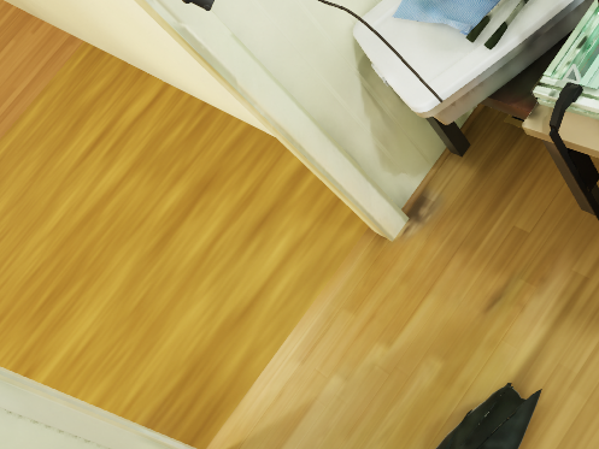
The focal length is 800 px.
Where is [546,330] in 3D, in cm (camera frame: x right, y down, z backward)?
(62.9, 27.2, -197.1)

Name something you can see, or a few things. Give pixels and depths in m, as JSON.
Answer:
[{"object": "white plastic bin", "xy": [504, 71], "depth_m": 1.804}]

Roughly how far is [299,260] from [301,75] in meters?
0.750

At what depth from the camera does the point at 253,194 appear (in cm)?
286.5

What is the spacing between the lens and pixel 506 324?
2.045m

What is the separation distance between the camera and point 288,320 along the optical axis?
2.480 meters

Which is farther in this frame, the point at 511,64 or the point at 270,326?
the point at 270,326

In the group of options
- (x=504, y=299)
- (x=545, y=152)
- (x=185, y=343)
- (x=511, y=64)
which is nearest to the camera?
(x=511, y=64)

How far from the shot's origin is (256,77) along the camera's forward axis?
1.892 meters

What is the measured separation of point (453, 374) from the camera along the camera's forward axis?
206.2 cm

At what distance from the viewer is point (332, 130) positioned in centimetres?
214.1

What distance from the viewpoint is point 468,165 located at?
2.381 meters

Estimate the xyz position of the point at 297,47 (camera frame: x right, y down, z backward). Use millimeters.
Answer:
(-4, -437, -1974)

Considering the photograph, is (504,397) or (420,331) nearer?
(504,397)

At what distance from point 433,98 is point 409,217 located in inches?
27.63

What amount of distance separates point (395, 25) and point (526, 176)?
613 millimetres

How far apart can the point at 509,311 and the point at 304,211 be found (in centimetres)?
86.5

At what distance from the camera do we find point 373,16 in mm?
2023
